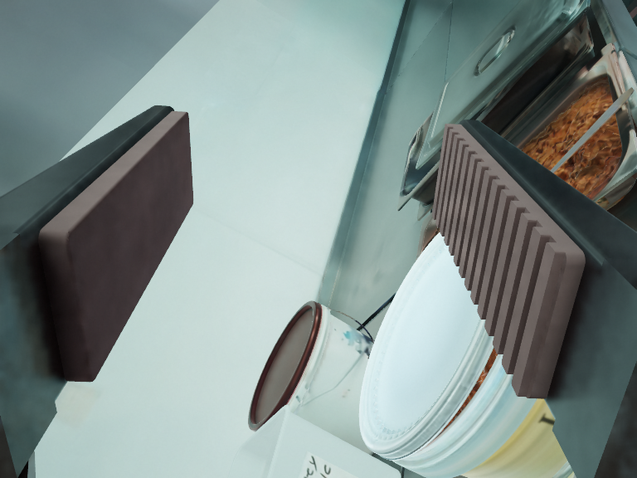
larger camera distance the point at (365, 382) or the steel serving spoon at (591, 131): The steel serving spoon at (591, 131)
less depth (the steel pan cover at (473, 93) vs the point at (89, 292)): The point at (89, 292)
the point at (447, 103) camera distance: 51 in
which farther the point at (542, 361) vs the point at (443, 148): The point at (443, 148)
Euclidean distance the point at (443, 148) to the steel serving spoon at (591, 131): 32 in
